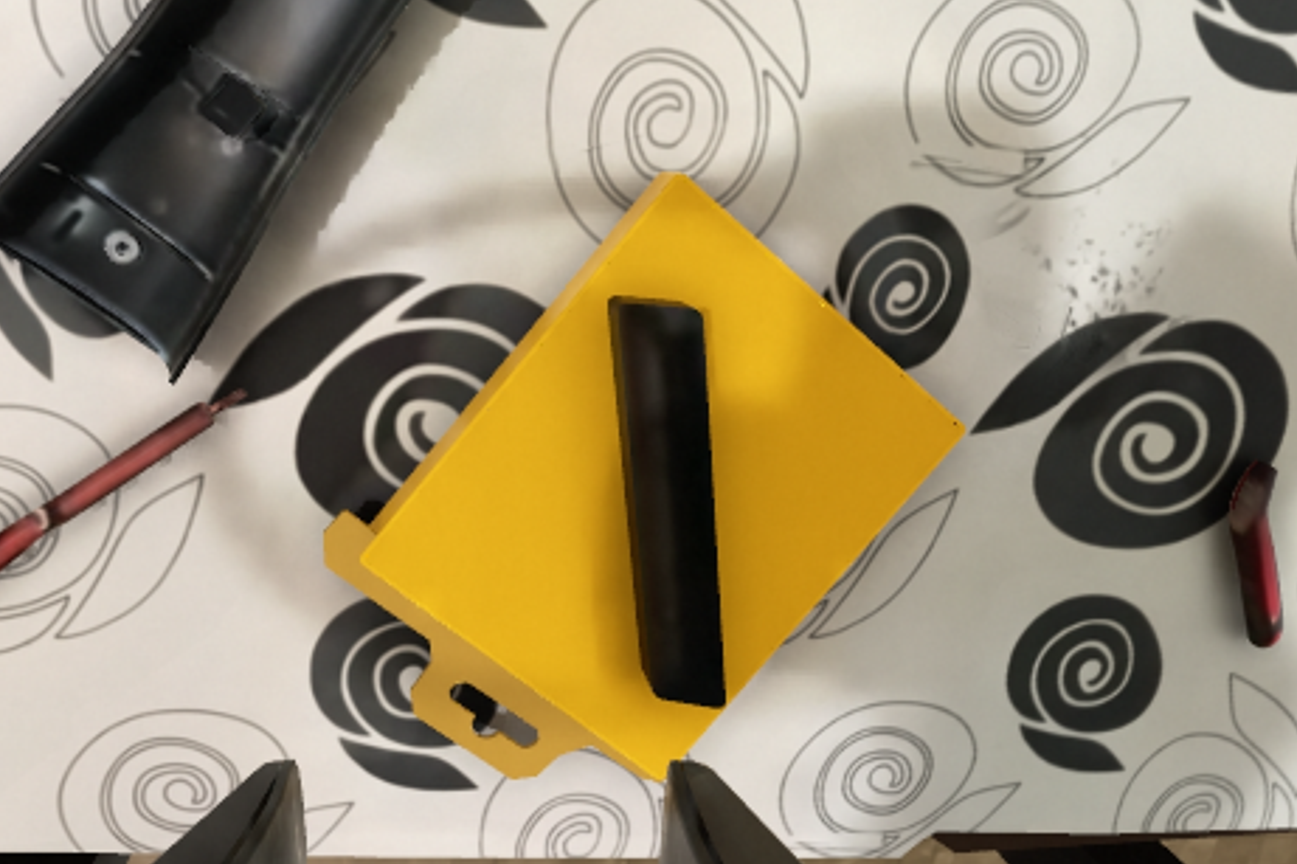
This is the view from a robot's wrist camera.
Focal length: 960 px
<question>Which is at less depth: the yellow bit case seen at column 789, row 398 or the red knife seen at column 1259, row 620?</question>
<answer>yellow bit case</answer>
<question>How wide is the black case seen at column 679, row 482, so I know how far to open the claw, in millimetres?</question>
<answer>21</answer>
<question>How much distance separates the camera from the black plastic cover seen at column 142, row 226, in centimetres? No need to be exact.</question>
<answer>22</answer>
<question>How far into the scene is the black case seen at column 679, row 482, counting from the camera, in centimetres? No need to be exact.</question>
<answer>23</answer>
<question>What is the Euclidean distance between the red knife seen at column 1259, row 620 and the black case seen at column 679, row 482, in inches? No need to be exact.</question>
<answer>8</answer>
